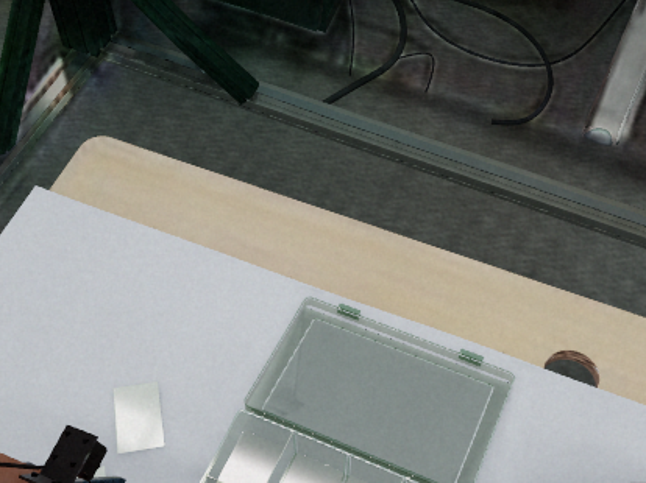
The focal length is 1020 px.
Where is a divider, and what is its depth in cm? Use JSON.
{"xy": [144, 404], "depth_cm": 89.4}
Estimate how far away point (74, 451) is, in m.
0.636
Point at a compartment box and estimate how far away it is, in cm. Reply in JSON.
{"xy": [319, 368], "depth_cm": 89.4}
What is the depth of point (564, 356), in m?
0.944
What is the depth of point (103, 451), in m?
0.645
